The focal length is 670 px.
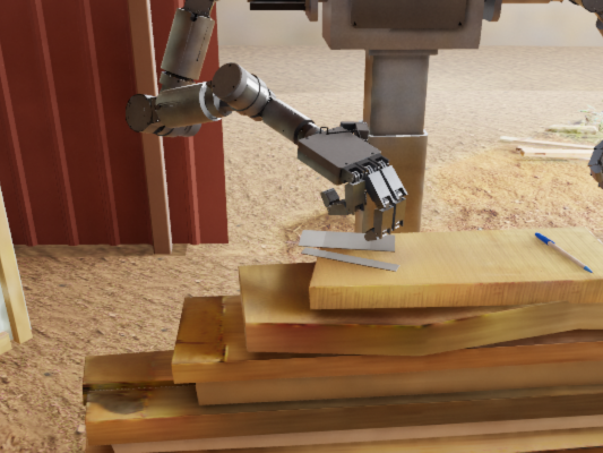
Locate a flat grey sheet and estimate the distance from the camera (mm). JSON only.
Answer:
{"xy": [388, 240], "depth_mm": 1146}

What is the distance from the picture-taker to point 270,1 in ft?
4.530

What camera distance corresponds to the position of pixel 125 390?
1087mm

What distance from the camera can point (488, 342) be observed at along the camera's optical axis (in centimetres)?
104.6

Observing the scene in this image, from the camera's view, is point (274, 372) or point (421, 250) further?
point (421, 250)

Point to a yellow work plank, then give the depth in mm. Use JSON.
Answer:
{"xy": [489, 271], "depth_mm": 1049}

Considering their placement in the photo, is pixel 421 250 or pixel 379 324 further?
pixel 421 250

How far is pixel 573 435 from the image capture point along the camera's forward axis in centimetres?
112.3

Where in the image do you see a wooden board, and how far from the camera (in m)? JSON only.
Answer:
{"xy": [181, 404], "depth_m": 1.062}

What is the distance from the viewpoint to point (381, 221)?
1048 mm

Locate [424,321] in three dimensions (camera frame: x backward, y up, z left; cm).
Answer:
(-102.6, -14.6, -19.1)

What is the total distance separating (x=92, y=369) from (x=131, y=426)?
0.471 feet

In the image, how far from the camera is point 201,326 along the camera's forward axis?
110.2 cm

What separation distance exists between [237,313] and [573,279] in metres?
0.547

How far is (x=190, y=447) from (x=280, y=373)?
0.199 metres

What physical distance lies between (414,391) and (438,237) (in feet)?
0.883

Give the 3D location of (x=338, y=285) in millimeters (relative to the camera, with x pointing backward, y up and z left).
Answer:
(-1006, -90, -56)

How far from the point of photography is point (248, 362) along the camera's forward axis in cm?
102.9

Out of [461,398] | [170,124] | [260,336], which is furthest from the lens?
[170,124]

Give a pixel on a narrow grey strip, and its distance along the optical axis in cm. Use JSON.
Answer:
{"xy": [327, 256], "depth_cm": 109.3}

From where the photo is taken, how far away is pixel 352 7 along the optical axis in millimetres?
1327
